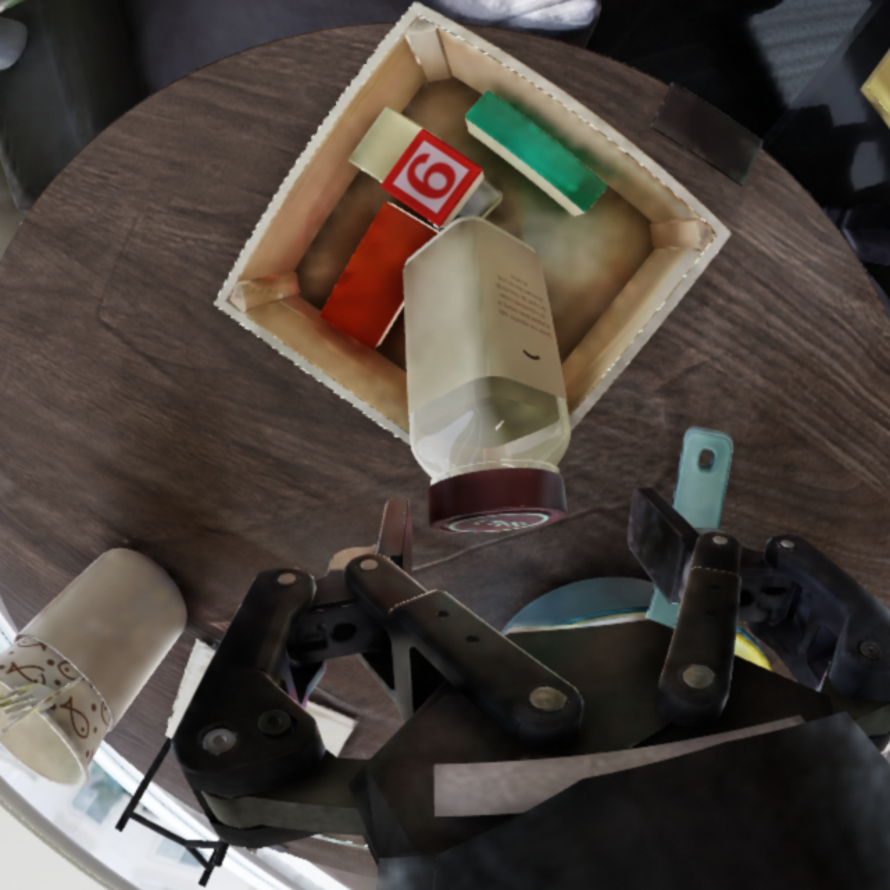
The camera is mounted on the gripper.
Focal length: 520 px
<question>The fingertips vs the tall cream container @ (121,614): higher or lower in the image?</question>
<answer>higher</answer>
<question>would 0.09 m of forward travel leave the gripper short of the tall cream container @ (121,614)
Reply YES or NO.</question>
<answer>NO</answer>
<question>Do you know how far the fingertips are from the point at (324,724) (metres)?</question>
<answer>0.271 m</answer>
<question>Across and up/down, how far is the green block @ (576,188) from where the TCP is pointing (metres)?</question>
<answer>0.025 m to the right, 0.110 m up</answer>
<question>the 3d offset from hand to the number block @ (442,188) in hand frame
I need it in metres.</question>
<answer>0.025 m to the left, 0.105 m up, 0.021 m forward</answer>
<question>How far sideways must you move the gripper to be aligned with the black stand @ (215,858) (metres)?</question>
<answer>0.192 m to the left</answer>
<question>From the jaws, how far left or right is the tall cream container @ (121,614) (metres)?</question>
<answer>0.210 m to the left</answer>
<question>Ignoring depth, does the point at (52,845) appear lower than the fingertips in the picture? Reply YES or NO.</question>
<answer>YES</answer>
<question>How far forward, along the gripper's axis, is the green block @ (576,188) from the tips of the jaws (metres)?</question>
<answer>0.036 m</answer>
